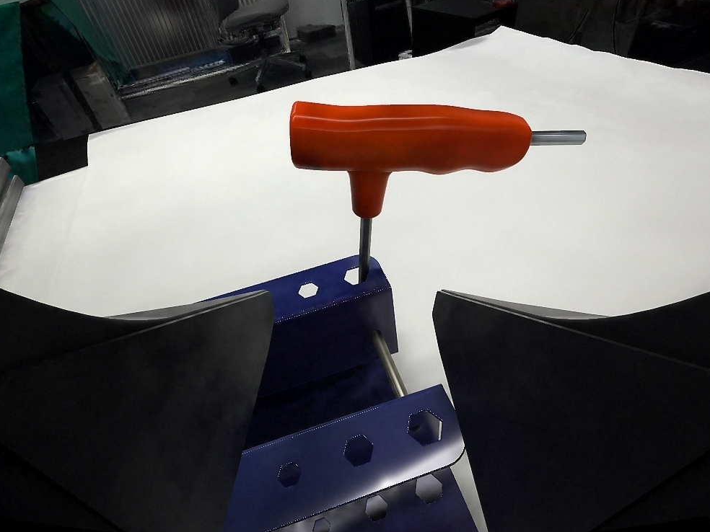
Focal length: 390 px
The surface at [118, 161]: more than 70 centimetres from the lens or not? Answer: no
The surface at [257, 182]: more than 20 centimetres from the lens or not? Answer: yes
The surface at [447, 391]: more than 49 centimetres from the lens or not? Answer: no
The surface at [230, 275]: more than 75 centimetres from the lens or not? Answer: no
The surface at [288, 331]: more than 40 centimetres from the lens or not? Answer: no
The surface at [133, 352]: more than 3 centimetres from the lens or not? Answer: yes
